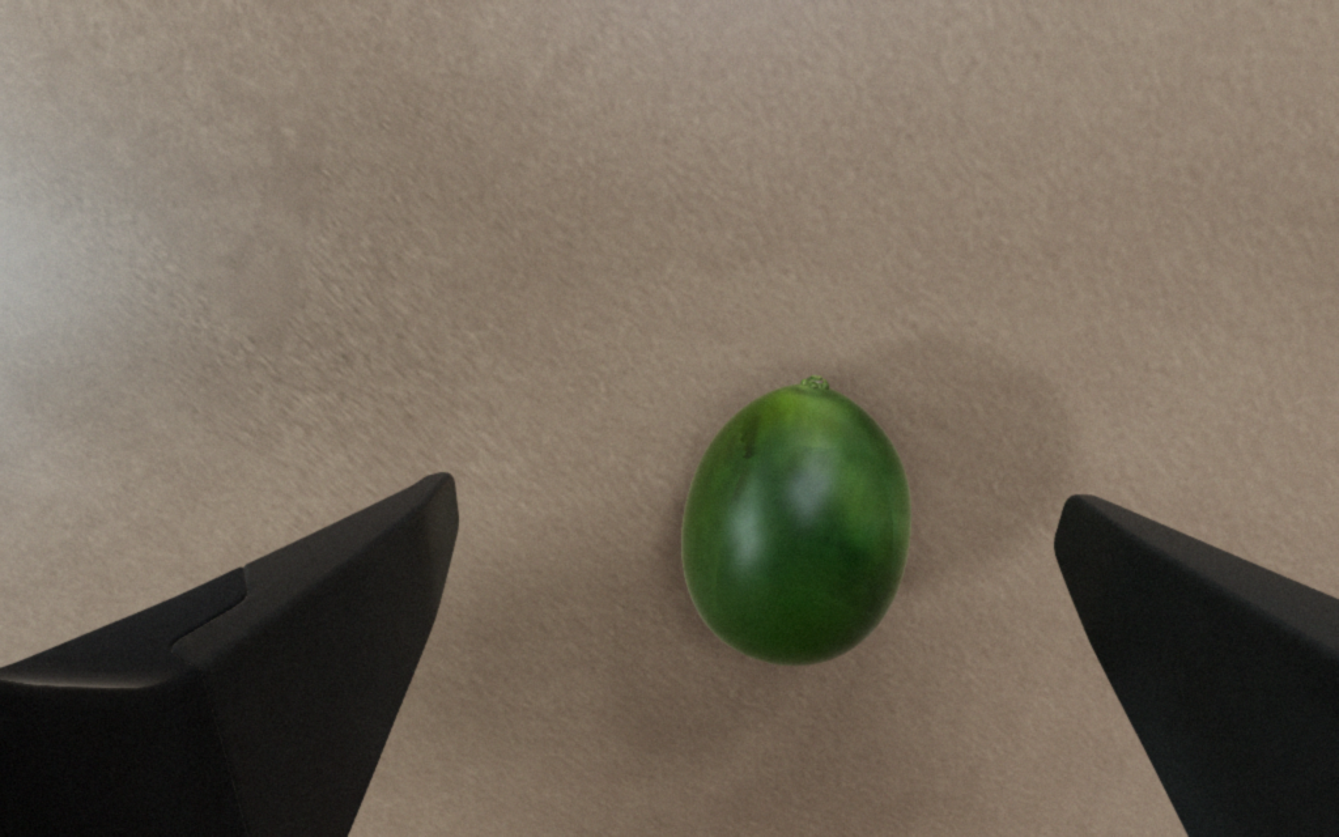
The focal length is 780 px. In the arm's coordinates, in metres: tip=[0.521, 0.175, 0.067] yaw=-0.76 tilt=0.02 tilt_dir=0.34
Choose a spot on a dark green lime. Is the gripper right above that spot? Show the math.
Dark green lime: at (791, 506)
Going straight down, the gripper lands at: (727, 310)
Error right in the image ≈ 0.014 m
Error up in the image ≈ -0.032 m
Image right, in the arm's axes = (cos(yaw), sin(yaw)) = (cos(-0.76), sin(-0.76)) = (0.725, -0.689)
Image up, in the arm's axes = (-sin(yaw), cos(yaw)) = (0.689, 0.725)
Move = error right · image right + error up · image up = 0.014 · (0.725, -0.689) + (-0.032) · (0.689, 0.725) = (-0.012, -0.033) m
Goal = tip + move = (0.521, 0.175) + (-0.012, -0.033) = (0.509, 0.142) m
Length of the move = √((-0.012)² + (-0.033)²) = 0.035 m
Lined up (within 0.02 m)? 0.035 ≥ 0.02, so no
